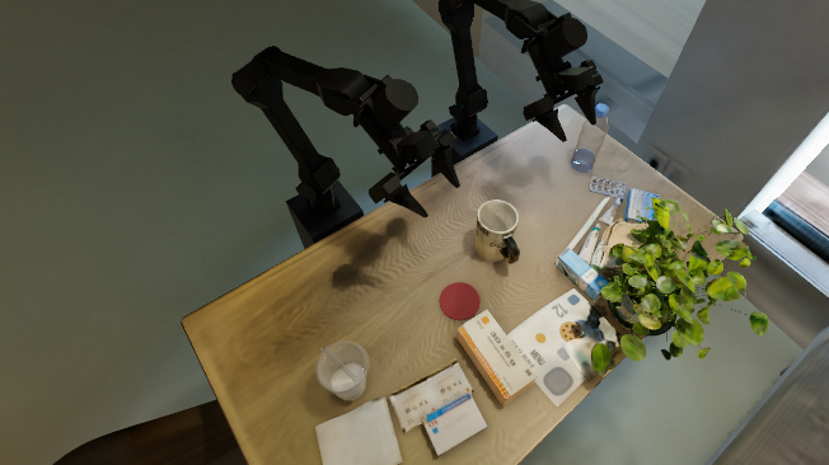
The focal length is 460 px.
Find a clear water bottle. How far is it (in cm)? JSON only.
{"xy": [590, 149], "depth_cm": 121.1}
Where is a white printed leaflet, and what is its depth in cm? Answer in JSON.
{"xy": [568, 315], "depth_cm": 101.9}
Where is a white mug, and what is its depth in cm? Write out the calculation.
Position in the image: (499, 214)
Edges: (497, 199), (497, 260)
Span in pixels = 260 - 199 = 61 px
Actual span ≈ 14.4 cm
Distance = focal length * actual span / span in pixels = 460 * 14.4 / 61 = 108.6 cm
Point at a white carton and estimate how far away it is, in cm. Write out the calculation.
Position in the image: (490, 339)
Edges: (471, 318), (521, 393)
Span in pixels = sqrt((521 - 471)^2 + (393 - 318)^2) = 90 px
Actual span ≈ 16.9 cm
Distance = focal length * actual span / span in pixels = 460 * 16.9 / 90 = 86.4 cm
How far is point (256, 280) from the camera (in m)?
1.033
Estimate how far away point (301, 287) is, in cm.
102.7
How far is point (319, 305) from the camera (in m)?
1.004
